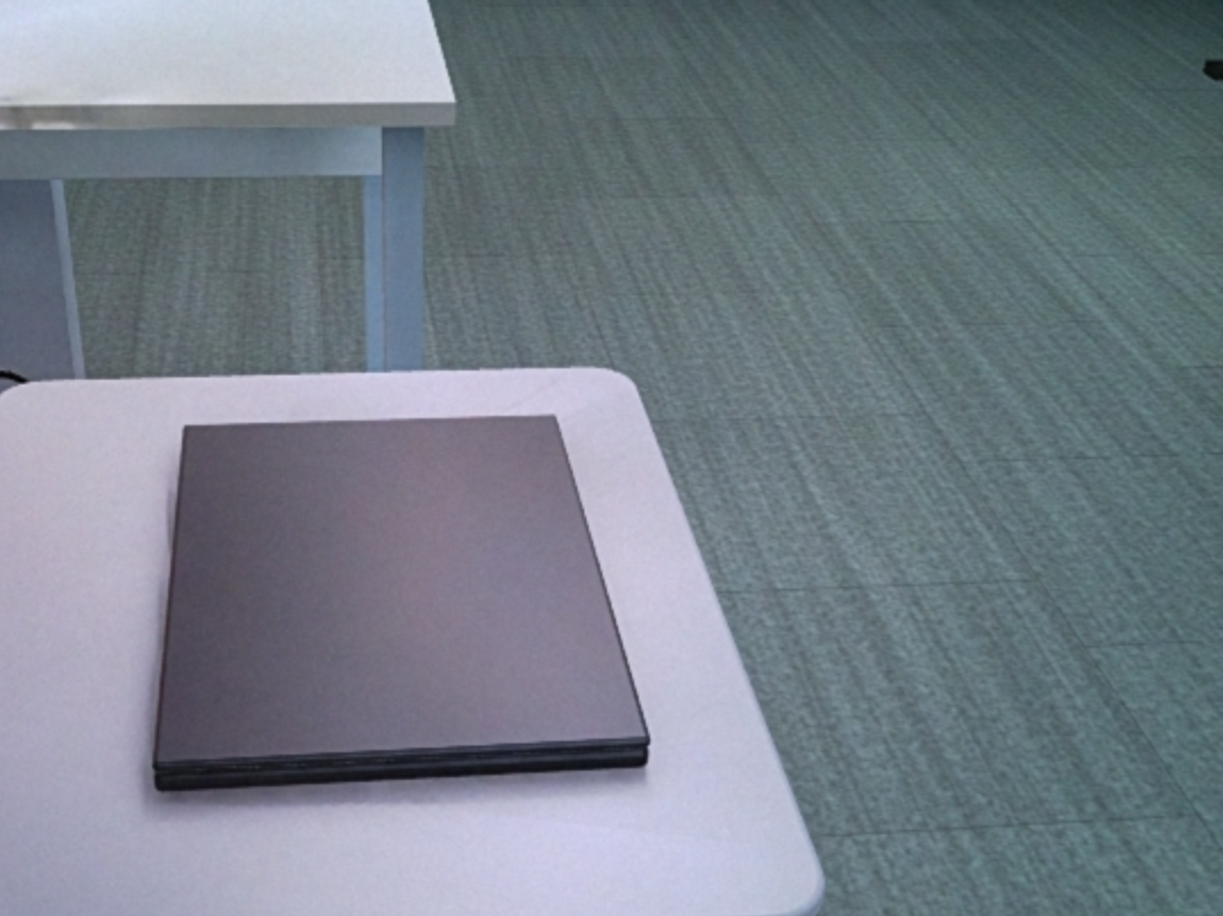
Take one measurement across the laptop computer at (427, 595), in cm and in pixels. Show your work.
Real size ≈ 22.9 cm
Opposite edges: (166, 609), (606, 586)
Size in pixels = √((606 − 166)² + (609 − 586)²) = 441 px
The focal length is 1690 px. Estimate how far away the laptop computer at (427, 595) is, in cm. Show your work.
Depth = focal length × real size / size in pixels = 1690 × 22.9 / 441 = 87.8 cm
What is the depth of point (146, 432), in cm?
105.4
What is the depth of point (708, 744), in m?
0.814
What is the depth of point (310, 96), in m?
1.753
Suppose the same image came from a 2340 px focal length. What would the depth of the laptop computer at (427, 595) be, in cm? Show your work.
Depth = focal length × real size / size in pixels = 2340 × 22.9 / 441 = 121.5 cm
